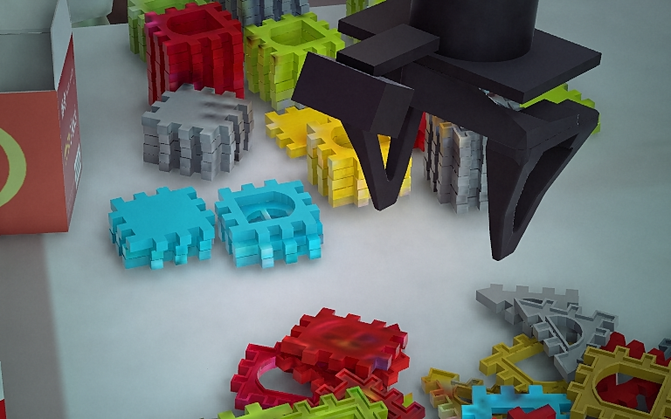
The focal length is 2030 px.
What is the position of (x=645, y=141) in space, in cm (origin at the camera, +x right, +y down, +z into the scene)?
(18.2, -4.0, 118.9)

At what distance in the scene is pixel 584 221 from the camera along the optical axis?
1.114 meters

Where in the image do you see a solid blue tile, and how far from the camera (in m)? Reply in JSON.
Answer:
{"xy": [178, 216], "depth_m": 1.082}

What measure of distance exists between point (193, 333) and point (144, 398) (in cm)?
5.8

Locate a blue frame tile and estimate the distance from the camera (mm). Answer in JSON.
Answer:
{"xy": [300, 201], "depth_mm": 1096}

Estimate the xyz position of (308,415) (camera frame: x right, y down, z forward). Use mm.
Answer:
(-12, 93, 911)

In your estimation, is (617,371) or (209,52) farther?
(209,52)

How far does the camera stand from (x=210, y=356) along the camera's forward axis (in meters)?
1.006

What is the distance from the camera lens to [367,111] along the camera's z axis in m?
0.842

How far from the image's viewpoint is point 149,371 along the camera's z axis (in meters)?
0.995

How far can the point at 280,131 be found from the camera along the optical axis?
3.903ft

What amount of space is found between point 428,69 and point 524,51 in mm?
45

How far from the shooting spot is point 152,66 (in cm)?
120.6

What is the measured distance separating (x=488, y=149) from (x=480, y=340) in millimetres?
152

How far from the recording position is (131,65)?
49.94 inches

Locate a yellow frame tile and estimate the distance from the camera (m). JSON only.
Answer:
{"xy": [611, 365], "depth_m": 0.956}

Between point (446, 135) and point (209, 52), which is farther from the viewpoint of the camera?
point (209, 52)

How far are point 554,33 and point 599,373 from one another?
40.4 cm

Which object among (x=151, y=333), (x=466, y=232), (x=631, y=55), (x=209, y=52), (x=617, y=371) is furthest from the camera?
(x=631, y=55)

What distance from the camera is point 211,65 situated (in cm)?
118.8
